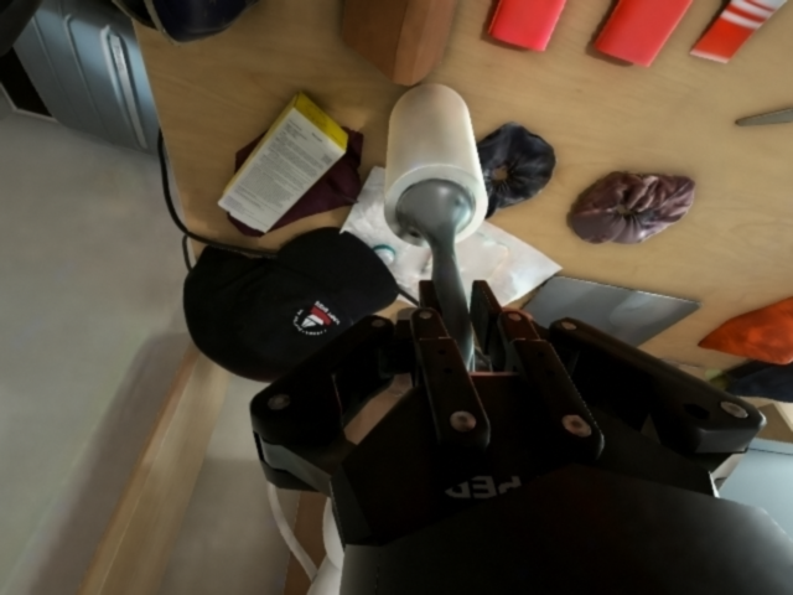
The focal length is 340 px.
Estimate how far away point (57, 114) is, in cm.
82.1
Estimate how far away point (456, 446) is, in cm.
7.1
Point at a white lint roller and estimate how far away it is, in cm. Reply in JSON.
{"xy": [445, 195], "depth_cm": 19.9}
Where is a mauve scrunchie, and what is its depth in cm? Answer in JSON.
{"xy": [659, 208], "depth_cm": 34.4}
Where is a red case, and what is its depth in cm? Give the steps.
Position in the image: (647, 26)
Edges: (616, 7), (667, 38)
Size in the image = √((667 − 616)² + (38 − 7)²) = 60 px
Actual size ≈ 4.1 cm
Depth = focal length × actual size ÷ size in the image = 340 × 4.1 ÷ 60 = 23.2 cm
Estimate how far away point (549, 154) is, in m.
0.31
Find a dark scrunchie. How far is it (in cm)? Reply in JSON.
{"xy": [535, 155], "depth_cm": 30.8}
